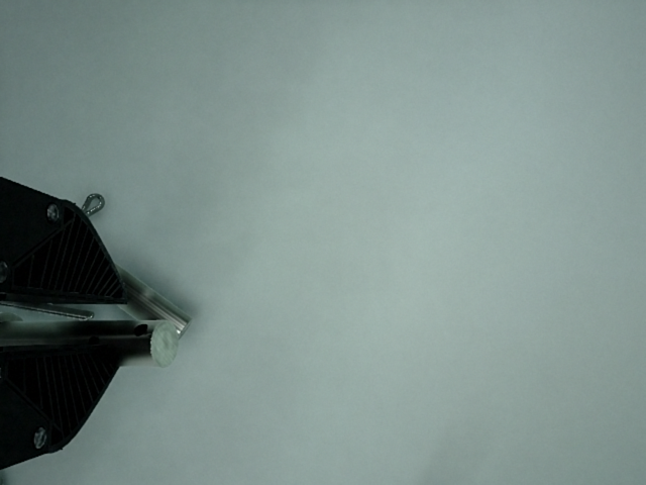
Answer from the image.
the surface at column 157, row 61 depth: 283 millimeters
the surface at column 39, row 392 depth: 145 millimeters
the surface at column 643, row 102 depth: 294 millimeters
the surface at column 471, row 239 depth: 278 millimeters
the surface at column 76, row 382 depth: 161 millimeters
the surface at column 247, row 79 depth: 284 millimeters
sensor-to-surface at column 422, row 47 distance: 292 millimeters
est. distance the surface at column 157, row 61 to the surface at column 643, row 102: 225 millimeters
